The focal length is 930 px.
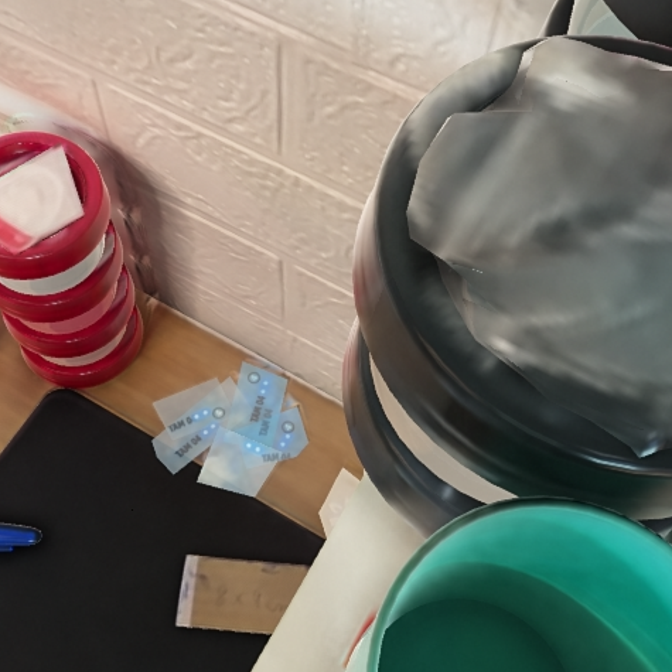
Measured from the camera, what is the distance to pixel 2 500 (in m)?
0.545

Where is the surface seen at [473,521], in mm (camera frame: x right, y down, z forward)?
(19, 25, 128)

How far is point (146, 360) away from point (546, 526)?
47.7 cm

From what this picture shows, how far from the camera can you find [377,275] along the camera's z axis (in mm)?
135

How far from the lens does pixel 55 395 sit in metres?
0.575

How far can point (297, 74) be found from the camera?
35.5cm

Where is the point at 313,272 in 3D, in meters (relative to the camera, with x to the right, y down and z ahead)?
(-0.012, -0.033, 0.475)

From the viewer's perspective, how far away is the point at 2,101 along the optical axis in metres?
0.494

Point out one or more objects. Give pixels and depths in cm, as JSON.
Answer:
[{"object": "white packet", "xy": [50, 204], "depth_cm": 44.3}, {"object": "crumpled grey sheet", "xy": [565, 215], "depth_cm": 13.1}]

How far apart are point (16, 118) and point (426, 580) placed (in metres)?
0.421

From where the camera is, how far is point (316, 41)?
0.335 metres

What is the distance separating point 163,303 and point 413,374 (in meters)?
0.495

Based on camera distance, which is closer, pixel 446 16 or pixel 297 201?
pixel 446 16

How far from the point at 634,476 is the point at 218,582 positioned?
1.448 feet

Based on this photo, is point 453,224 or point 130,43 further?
point 130,43

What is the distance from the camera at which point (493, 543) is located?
0.499 ft

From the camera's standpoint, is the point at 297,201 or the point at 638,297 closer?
the point at 638,297

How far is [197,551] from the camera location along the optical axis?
1.781 ft
